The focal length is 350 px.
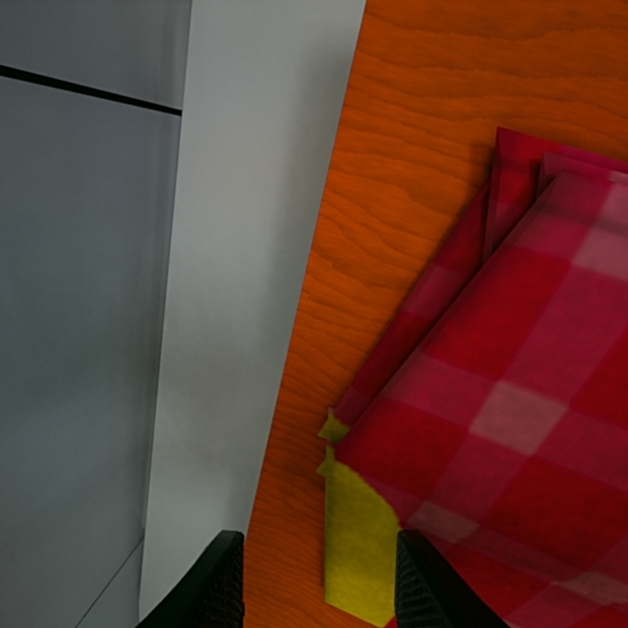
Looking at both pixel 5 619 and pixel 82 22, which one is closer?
pixel 82 22

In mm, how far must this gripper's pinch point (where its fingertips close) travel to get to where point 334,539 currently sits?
21

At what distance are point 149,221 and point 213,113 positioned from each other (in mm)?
71

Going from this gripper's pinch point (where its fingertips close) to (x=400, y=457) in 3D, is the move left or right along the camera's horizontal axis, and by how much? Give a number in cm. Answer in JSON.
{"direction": "right", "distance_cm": 2.0}

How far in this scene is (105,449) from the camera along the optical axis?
0.24 m

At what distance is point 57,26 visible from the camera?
12.3cm

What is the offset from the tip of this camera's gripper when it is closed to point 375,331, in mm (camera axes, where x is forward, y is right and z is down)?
(2, 15, -64)

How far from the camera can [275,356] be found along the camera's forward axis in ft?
0.72

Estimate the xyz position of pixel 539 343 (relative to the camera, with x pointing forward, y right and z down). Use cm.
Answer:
(6.7, 4.4, 0.6)

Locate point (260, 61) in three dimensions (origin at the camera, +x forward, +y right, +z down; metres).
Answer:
(0.160, -0.024, -0.116)

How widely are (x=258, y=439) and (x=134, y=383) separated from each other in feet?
0.32

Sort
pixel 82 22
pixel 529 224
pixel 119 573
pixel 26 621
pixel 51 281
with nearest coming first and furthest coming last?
pixel 529 224, pixel 82 22, pixel 51 281, pixel 26 621, pixel 119 573

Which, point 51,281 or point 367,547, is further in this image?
point 51,281

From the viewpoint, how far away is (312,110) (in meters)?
0.16

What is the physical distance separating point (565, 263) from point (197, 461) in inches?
11.41

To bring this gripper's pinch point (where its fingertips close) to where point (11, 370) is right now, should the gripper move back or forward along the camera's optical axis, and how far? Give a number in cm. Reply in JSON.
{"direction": "forward", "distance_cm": 6.0}

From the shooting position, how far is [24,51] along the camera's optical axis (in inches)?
4.56

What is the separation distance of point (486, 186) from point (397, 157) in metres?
0.02

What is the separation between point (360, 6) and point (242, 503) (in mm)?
326

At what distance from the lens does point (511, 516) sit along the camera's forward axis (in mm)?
83

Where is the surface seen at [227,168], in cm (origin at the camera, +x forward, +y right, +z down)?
(18.3, -4.6, -7.7)

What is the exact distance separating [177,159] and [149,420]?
0.20m

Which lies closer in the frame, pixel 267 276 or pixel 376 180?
pixel 376 180

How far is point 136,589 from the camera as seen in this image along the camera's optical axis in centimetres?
39.0

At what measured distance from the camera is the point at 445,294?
8.1cm

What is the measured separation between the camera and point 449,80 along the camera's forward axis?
69 mm

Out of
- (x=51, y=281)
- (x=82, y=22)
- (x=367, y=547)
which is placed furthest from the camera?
(x=51, y=281)
